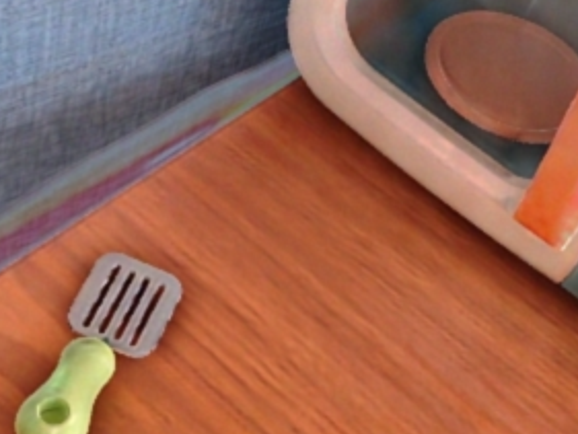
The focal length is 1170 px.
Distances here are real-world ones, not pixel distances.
[request] Give me the direct distance from point column 138, row 383 to point column 478, row 280.
[reply] 0.153 m
[request] If you measured from the camera, how much farther would point column 17, row 132 be than point column 134, row 338?
[reply] 0.080 m
[request] What's the range from the camera to point column 478, row 280?
[reply] 0.492 m
[request] For this image, determine the depth of point column 293, row 116.
[reply] 0.530 m
